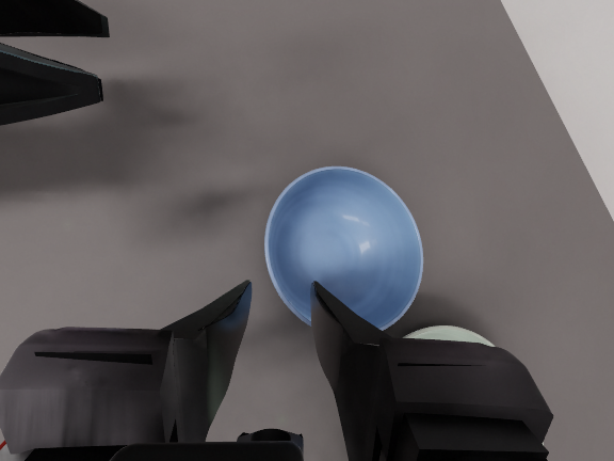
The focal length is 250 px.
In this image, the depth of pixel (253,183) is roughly 0.24 metres.
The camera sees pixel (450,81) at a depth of 0.37 metres.
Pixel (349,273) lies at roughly 0.24 metres from the camera.
